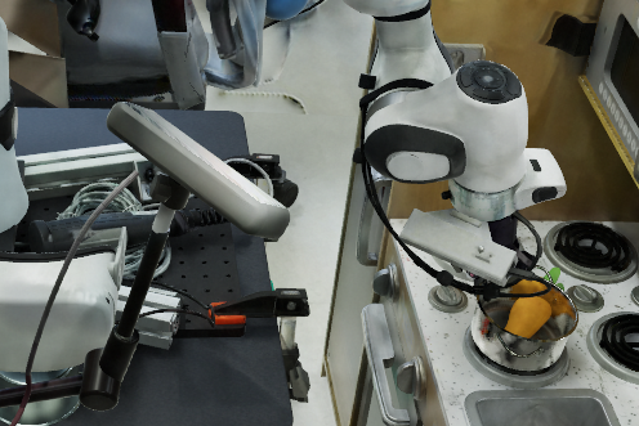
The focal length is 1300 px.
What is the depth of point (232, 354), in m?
1.375
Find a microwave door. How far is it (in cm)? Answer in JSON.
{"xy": [637, 55], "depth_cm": 158.8}
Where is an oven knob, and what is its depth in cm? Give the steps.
Location: (403, 372)
Edges: (407, 361), (407, 393)
Apparent size = 393 − 361 = 32 px
Real size ≈ 4.2 cm
Distance from the camera = focal length × real size / apparent size = 1300 × 4.2 / 32 = 170.6 cm
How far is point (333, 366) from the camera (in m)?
2.297
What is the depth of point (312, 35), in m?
3.440
